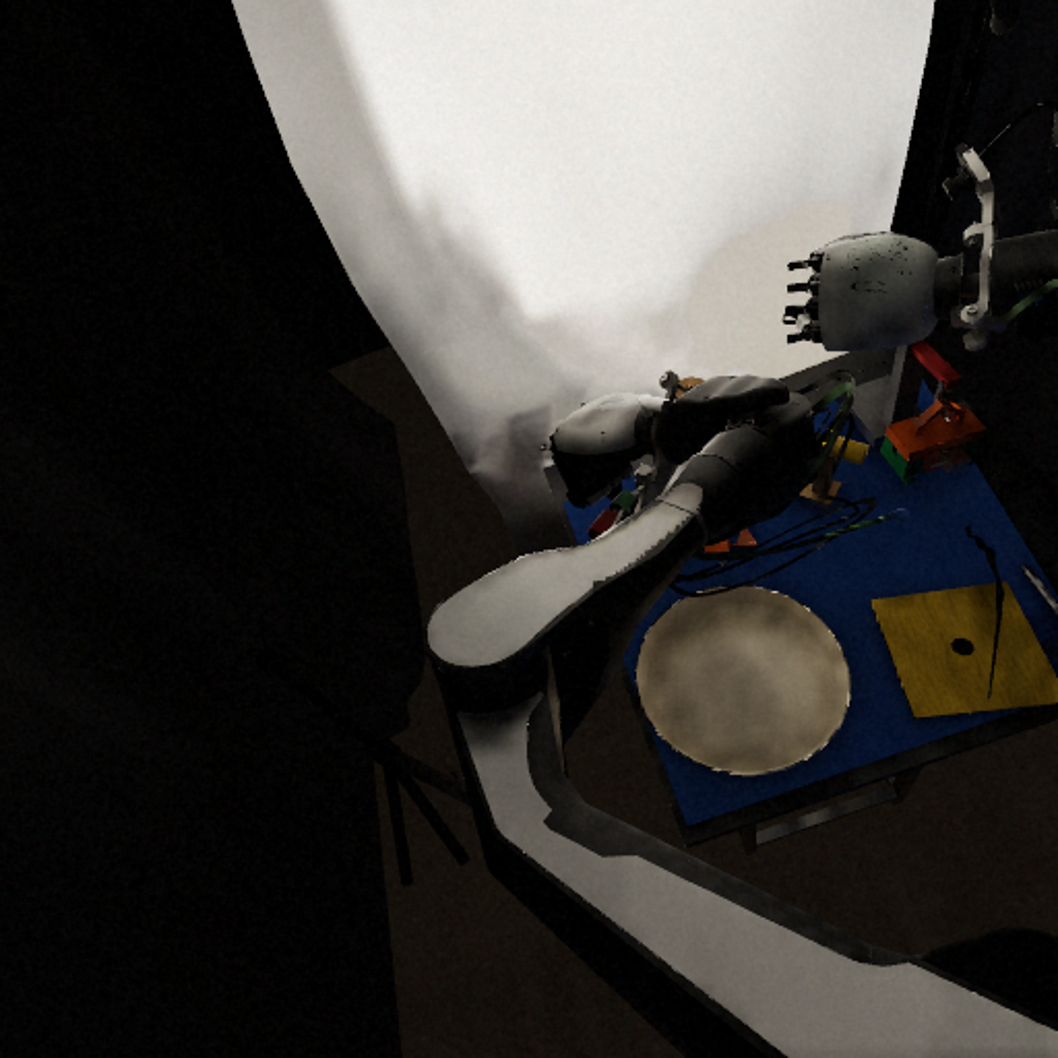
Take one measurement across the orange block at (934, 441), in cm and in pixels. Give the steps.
Actual span: about 7.2 cm
Opposite edges: (921, 415), (952, 475)
Span in pixels = sqrt((952 - 921)^2 + (475 - 415)^2) = 68 px
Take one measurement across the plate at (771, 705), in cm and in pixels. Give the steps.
Actual span: about 19.9 cm
Opposite edges: (640, 703), (847, 661)
Span in pixels = sqrt((847 - 640)^2 + (703 - 661)^2) = 211 px
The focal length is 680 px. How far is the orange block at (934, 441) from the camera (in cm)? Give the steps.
Distance = focal length * actual span / span in pixels = 680 * 7.2 / 68 = 72.0 cm
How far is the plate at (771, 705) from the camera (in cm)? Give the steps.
Distance = focal length * actual span / span in pixels = 680 * 19.9 / 211 = 64.1 cm
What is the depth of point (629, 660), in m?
0.721
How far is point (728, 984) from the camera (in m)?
0.207
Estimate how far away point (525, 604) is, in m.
0.337
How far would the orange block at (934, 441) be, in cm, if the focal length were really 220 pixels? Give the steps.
Distance = focal length * actual span / span in pixels = 220 * 7.2 / 68 = 23.3 cm
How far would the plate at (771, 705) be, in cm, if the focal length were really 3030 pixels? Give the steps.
Distance = focal length * actual span / span in pixels = 3030 * 19.9 / 211 = 285.8 cm
